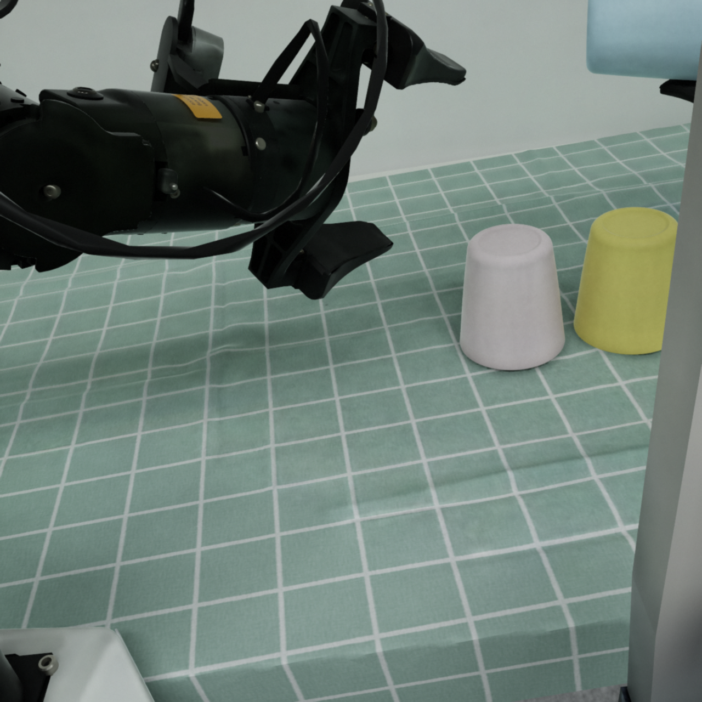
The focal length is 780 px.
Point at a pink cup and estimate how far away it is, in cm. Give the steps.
Location: (504, 284)
Edge pixels: (512, 223), (512, 370)
Apparent span = 370 - 223 = 147 px
Real span ≈ 10.2 cm
Distance = focal length · real span / apparent span = 780 · 10.2 / 147 = 54.1 cm
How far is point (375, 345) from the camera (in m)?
0.597
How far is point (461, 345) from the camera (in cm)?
57.4
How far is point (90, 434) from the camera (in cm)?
55.6
